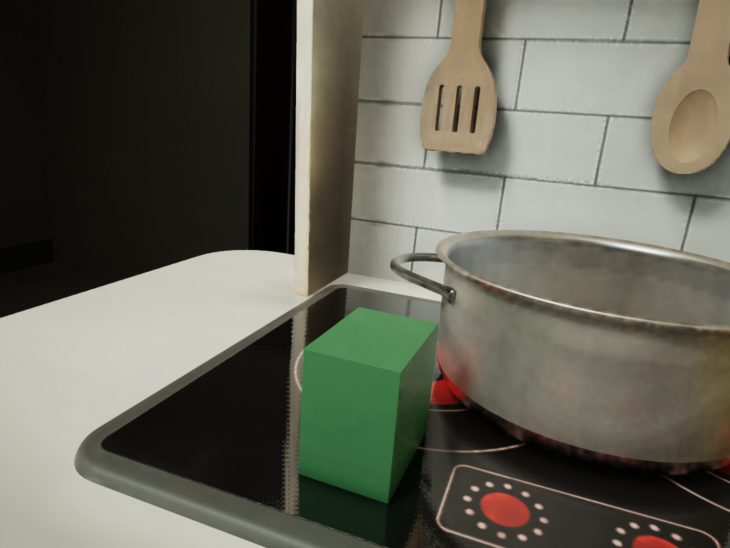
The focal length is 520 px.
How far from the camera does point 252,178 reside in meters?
1.155

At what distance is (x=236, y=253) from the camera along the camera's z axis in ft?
1.261

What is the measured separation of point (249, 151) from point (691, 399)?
110.4cm

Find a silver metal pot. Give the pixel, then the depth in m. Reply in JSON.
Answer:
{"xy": [569, 306], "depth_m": 0.136}

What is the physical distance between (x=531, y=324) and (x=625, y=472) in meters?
0.055

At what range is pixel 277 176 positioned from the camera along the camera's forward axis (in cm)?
116.7

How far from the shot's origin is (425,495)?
13.9 centimetres

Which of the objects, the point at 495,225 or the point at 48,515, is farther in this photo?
the point at 495,225

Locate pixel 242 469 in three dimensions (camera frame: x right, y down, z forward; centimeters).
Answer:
(-3.4, 5.4, 14.4)

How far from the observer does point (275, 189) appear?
1.171 metres

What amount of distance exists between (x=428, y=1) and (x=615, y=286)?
19.1 centimetres

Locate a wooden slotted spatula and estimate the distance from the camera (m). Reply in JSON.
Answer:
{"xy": [471, 63], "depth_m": 0.275}

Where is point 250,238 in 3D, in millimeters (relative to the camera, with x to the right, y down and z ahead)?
(-264, -81, 1193)

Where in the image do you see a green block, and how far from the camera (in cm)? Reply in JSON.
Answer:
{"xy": [379, 435], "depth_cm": 13.0}

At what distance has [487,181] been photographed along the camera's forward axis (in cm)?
30.9

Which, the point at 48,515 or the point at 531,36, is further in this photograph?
the point at 531,36

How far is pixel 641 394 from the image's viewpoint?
139 millimetres

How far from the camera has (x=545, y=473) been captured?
0.152 meters

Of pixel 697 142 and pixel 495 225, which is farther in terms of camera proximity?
pixel 495 225
